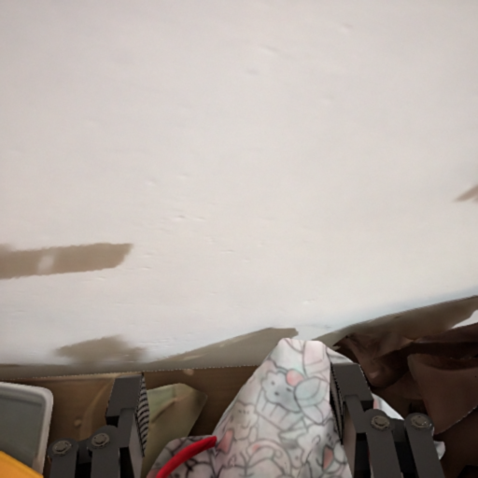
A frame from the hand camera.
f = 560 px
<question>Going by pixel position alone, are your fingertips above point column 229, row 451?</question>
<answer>yes</answer>
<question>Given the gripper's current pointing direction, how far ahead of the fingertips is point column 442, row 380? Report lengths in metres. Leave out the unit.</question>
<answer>0.144</answer>
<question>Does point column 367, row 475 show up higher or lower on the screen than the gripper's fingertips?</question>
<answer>lower</answer>
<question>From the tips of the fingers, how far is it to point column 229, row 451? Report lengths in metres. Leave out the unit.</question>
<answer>0.176</answer>
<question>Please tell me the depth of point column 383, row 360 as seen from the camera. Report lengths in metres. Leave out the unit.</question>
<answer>0.423</answer>
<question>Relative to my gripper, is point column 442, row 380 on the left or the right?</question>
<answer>right</answer>
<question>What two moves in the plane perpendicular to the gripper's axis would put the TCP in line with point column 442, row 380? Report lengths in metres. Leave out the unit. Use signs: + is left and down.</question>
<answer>[-0.143, 0.128]</answer>
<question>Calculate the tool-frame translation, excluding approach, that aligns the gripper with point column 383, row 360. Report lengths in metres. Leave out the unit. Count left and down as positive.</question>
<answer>[-0.120, 0.150]</answer>
